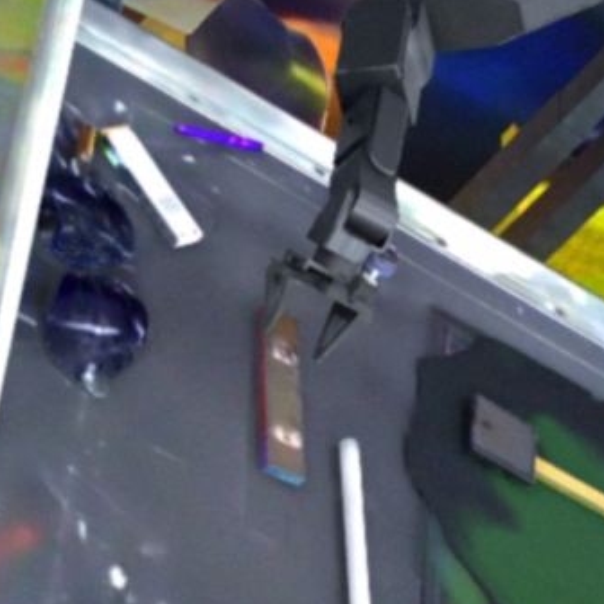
The image puts the grey square block located at column 493, row 423 at a depth of 3.68m.
In camera coordinates, the white remote control located at column 132, row 153 has a depth of 3.59m.
The long yellow strip located at column 545, row 473 is at a depth of 3.69m.
The long brown block located at column 277, row 344 has a depth from the camera of 3.53m.
